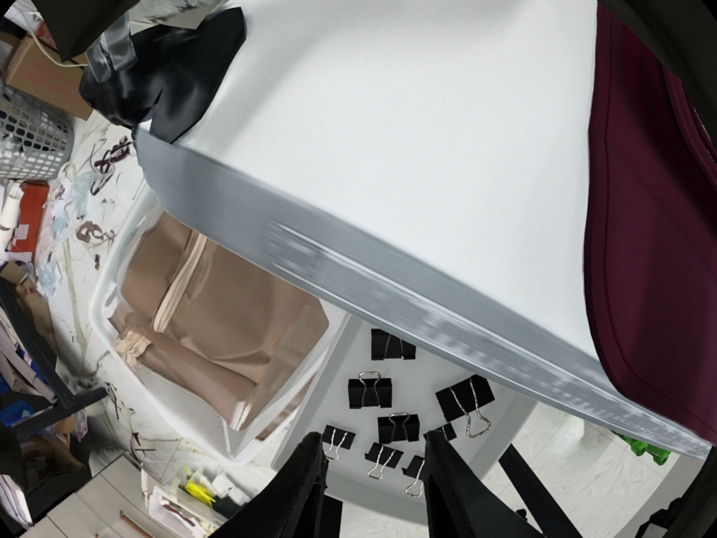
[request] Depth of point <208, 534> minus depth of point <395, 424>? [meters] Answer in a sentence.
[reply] The front-to-back separation from point <395, 424> back to point <208, 534> is 0.600 m.
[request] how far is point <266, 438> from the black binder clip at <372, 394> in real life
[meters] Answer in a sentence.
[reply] The direct distance between the black binder clip at <372, 394> and point <266, 438> works out to 0.159 m.
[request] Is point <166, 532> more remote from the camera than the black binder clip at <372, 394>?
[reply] Yes
